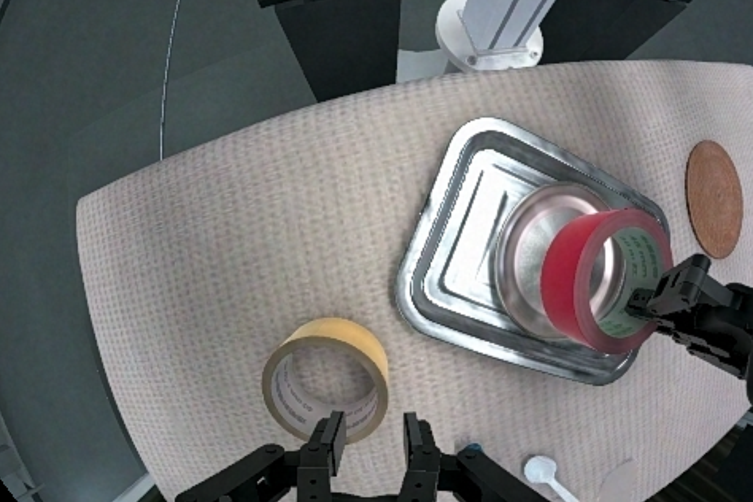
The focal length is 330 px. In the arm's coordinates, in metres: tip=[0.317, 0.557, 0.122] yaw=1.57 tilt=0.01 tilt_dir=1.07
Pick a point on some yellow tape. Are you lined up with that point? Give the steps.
Yellow tape: at (280, 377)
Going straight down, the gripper lands at: (378, 366)
Gap right in the image ≈ -0.075 m
Gap up in the image ≈ 0.000 m
Image right, in the arm's axes = (cos(yaw), sin(yaw)) = (cos(1.57), sin(1.57)) = (0.001, 1.000)
Image up, in the arm's axes = (-sin(yaw), cos(yaw)) = (-1.000, 0.001)
Move = gap right × image right + gap up × image up = -0.075 × (0.001, 1.000) + 0.000 × (-1.000, 0.001) = (0.000, -0.075) m
Target = tip + move = (0.317, 0.557) + (0.000, -0.075) = (0.317, 0.482) m
Distance to move = √(0.000² + (-0.075)²) = 0.075 m
Lined up (within 0.02 m)? 0.075 ≥ 0.02, so no
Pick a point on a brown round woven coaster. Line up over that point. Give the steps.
Brown round woven coaster: at (712, 223)
Going straight down, the gripper lands at: (378, 366)
Gap right in the image ≈ 0.410 m
Gap up in the image ≈ 0.113 m
Image right, in the arm's axes = (cos(yaw), sin(yaw)) = (cos(1.57), sin(1.57)) = (0.001, 1.000)
Image up, in the arm's axes = (-sin(yaw), cos(yaw)) = (-1.000, 0.001)
Move = gap right × image right + gap up × image up = 0.410 × (0.001, 1.000) + 0.113 × (-1.000, 0.001) = (-0.113, 0.410) m
Target = tip + move = (0.317, 0.557) + (-0.113, 0.410) = (0.204, 0.967) m
Distance to move = √((-0.113)² + 0.410²) = 0.425 m
Already lined up (within 0.02 m)? 0.425 ≥ 0.02, so no
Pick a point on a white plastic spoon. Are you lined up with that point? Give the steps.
White plastic spoon: at (540, 464)
Going straight down, the gripper lands at: (378, 366)
Gap right in the image ≈ 0.166 m
Gap up in the image ≈ -0.134 m
Image right, in the arm's axes = (cos(yaw), sin(yaw)) = (cos(1.57), sin(1.57)) = (0.001, 1.000)
Image up, in the arm's axes = (-sin(yaw), cos(yaw)) = (-1.000, 0.001)
Move = gap right × image right + gap up × image up = 0.166 × (0.001, 1.000) + (-0.134) × (-1.000, 0.001) = (0.134, 0.166) m
Target = tip + move = (0.317, 0.557) + (0.134, 0.166) = (0.451, 0.723) m
Distance to move = √(0.134² + 0.166²) = 0.213 m
Lined up (within 0.02 m)? 0.213 ≥ 0.02, so no
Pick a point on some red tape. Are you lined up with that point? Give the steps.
Red tape: at (564, 254)
Going straight down, the gripper lands at: (378, 366)
Gap right in the image ≈ 0.126 m
Gap up in the image ≈ 0.096 m
Image right, in the arm's axes = (cos(yaw), sin(yaw)) = (cos(1.57), sin(1.57)) = (0.001, 1.000)
Image up, in the arm's axes = (-sin(yaw), cos(yaw)) = (-1.000, 0.001)
Move = gap right × image right + gap up × image up = 0.126 × (0.001, 1.000) + 0.096 × (-1.000, 0.001) = (-0.096, 0.126) m
Target = tip + move = (0.317, 0.557) + (-0.096, 0.126) = (0.221, 0.683) m
Distance to move = √((-0.096)² + 0.126²) = 0.158 m
Lined up (within 0.02 m)? 0.158 ≥ 0.02, so no
